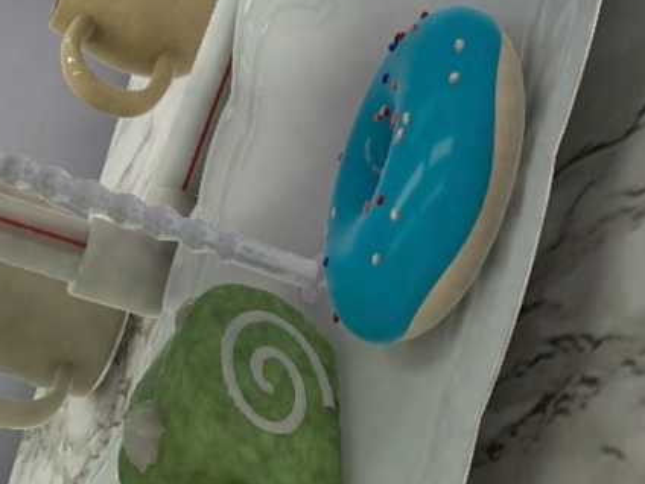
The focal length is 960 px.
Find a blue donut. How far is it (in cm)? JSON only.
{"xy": [432, 149], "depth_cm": 16.1}
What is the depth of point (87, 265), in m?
0.38
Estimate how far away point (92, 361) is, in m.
0.48
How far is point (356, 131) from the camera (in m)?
0.21
